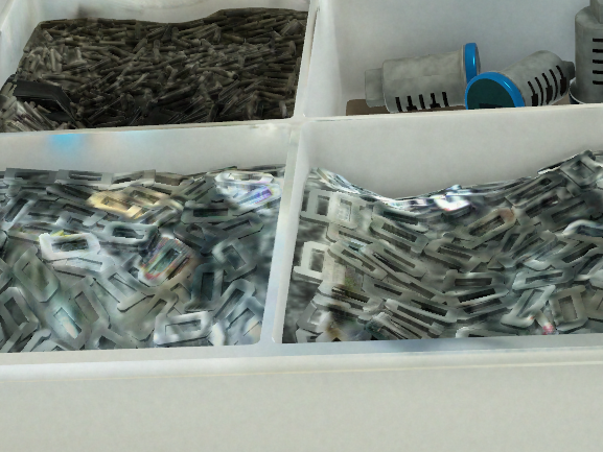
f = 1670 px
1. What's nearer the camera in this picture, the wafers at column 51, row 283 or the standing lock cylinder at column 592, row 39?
The closer one is the wafers.
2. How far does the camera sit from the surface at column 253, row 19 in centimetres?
I'd say 41.4 centimeters.
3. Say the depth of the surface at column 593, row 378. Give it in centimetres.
Looks like 28.0 centimeters.
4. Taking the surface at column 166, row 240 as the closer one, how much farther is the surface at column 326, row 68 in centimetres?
by 6.2 centimeters
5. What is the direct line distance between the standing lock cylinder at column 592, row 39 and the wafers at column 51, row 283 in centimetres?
About 14.9 centimeters, straight-line.
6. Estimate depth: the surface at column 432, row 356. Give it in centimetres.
Estimated at 27.7 centimeters.
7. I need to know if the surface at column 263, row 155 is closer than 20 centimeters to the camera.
no
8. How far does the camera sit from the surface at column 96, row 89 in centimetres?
Depth: 40.2 centimeters.
